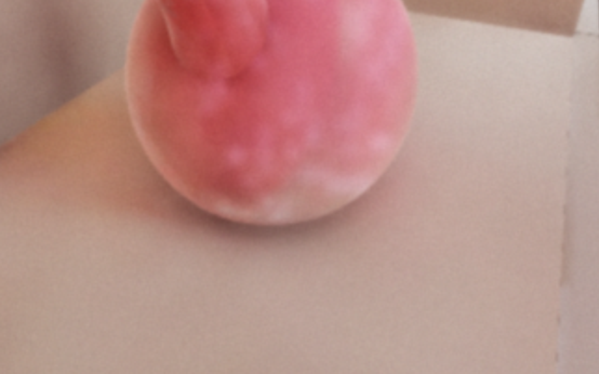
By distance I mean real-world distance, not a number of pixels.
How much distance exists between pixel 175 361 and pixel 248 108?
8.7 cm

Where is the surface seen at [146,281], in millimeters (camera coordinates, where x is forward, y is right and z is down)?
(226, -58, 36)

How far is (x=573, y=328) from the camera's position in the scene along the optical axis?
0.679 feet

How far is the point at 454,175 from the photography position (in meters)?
0.28

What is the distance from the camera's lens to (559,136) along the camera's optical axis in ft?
1.04

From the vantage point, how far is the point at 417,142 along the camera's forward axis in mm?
310

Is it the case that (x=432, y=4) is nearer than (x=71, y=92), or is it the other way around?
(x=71, y=92)

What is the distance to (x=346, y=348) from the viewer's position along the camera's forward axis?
0.20m

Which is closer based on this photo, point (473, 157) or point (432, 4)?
point (473, 157)

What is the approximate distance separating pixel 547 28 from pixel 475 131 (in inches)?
6.86

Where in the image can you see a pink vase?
(270, 23)

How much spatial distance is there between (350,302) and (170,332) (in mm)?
65

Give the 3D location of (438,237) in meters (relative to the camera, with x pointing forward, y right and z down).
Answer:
(0.247, 0.059, 0.021)

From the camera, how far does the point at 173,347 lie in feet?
0.66

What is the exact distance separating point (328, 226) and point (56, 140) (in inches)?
5.92

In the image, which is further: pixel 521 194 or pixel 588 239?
pixel 521 194

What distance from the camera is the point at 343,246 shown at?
0.24m

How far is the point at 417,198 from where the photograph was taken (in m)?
0.27
